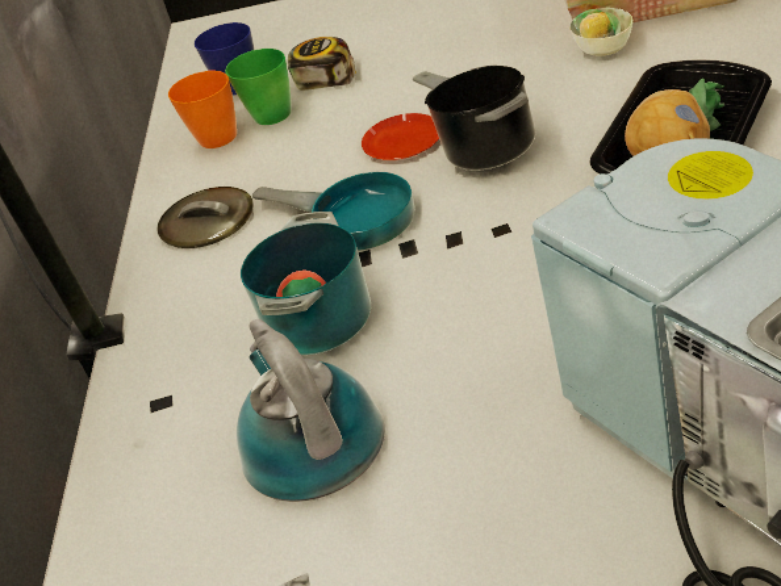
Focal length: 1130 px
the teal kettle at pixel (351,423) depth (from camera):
0.94 m
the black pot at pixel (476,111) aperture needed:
0.11 m
